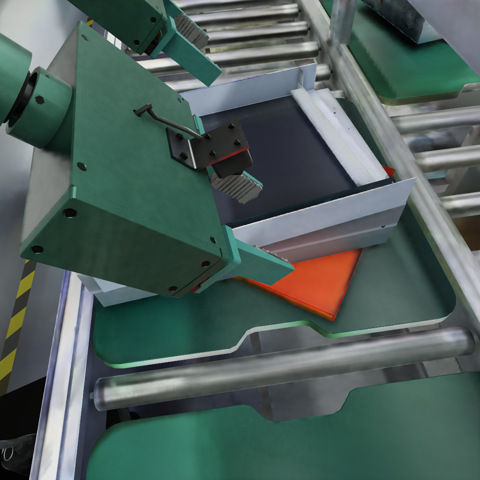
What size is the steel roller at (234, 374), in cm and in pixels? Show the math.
Actual size ~ 48.9 cm
Endpoints: (89, 396), (474, 338)
Size in the image = sqrt((474 - 89)**2 + (396 - 338)**2) = 389 px
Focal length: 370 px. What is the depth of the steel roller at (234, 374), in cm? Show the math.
Depth = focal length * actual size / size in the image = 370 * 48.9 / 389 = 46.5 cm
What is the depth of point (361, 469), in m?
0.39
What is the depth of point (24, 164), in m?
1.86
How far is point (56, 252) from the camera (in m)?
0.16
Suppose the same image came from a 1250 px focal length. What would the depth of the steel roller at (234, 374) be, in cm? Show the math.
Depth = focal length * actual size / size in the image = 1250 * 48.9 / 389 = 157.1 cm
